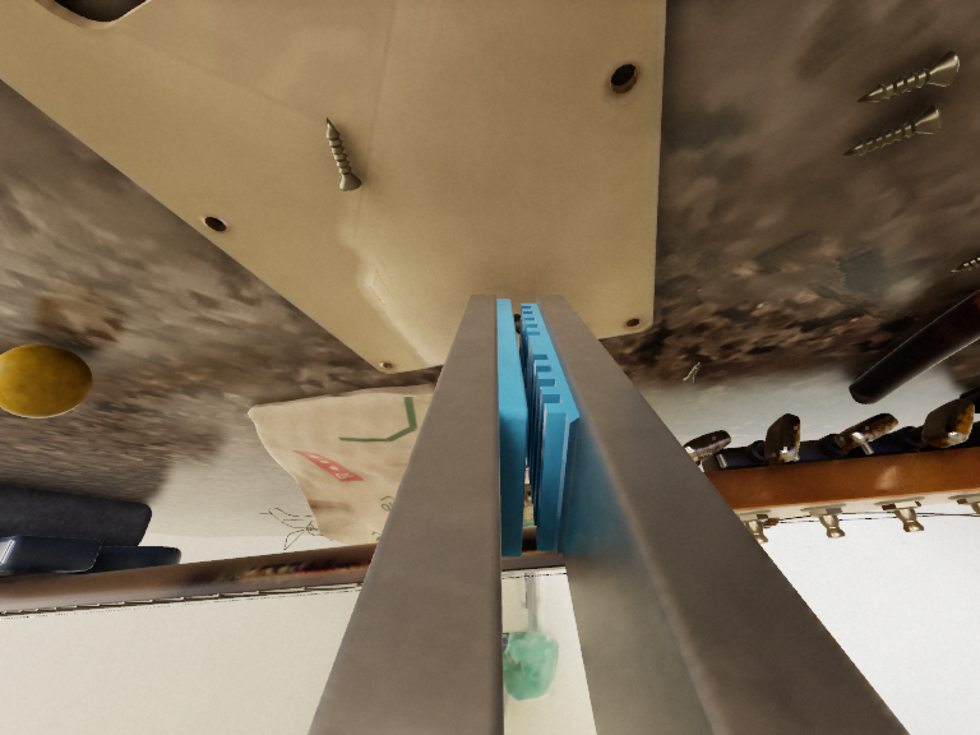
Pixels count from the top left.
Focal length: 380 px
**So is the guitar at 893,477 left of the fingers, or right of them? Reply in plain English.**
Easy: right.

**i need the depth for the guitar at 893,477
Reply in plain English.**
Looks like 0.132 m.

**Distance from the jaw tips to the yellow screwdriver at 32,379 along the approach axis? Reply in plain English.**
Around 0.023 m forward.

**Aligning with the yellow screwdriver at 32,379. Lateral correction? Vertical correction? Reply in plain English.**
Go 0.144 m to the left and 0.020 m down.

